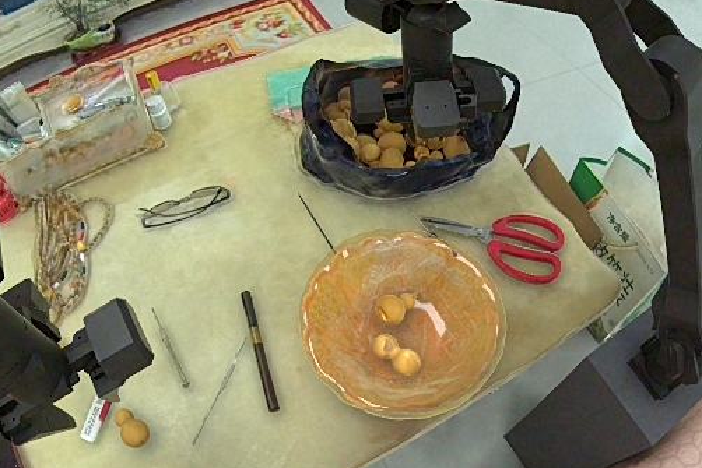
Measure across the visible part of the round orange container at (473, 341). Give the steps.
True size ≈ 21.9 cm
Edge pixels: (299, 323), (505, 323)
Size in pixels = 505 - 299 = 206 px
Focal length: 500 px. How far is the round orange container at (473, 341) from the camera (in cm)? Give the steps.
Distance from the camera = focal length × true size / size in pixels = 500 × 21.9 / 206 = 53.2 cm
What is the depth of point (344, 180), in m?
0.658
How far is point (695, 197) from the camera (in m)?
0.358
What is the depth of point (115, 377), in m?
0.343
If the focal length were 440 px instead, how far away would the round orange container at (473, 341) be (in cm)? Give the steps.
Distance from the camera = focal length × true size / size in pixels = 440 × 21.9 / 206 = 46.8 cm
